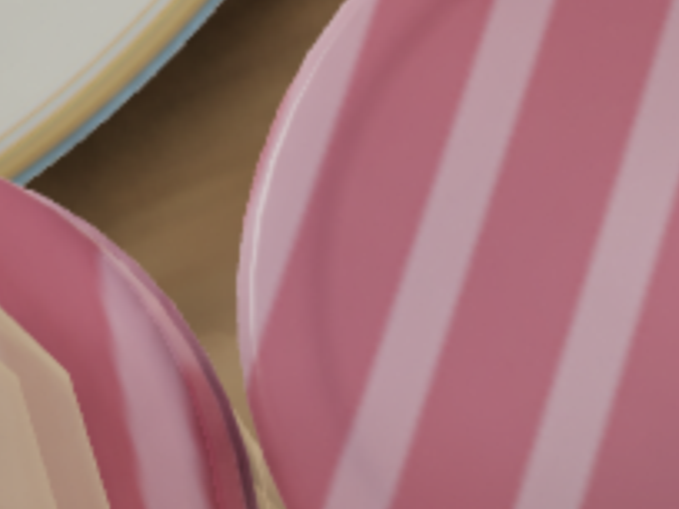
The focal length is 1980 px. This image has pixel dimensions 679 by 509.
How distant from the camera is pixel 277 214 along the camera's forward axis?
0.171 meters

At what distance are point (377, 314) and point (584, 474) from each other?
0.022m

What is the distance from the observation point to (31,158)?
0.847ft

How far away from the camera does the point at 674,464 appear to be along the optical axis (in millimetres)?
158

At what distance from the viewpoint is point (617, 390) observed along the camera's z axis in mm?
161

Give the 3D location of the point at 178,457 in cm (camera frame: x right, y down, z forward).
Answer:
(-1.3, 1.7, 16.7)

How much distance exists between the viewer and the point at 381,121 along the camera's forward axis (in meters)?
0.172

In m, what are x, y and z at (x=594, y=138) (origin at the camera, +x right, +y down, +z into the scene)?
(0.022, -0.010, 0.167)

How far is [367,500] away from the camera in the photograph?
0.162 meters

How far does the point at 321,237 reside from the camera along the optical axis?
17.0 cm

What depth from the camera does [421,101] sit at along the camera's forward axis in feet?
0.563

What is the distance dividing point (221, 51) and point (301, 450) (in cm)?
12.7

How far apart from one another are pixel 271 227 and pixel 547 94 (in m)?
0.026

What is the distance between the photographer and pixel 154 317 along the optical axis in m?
0.173

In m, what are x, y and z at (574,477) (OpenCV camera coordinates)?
(0.019, 0.018, 0.160)
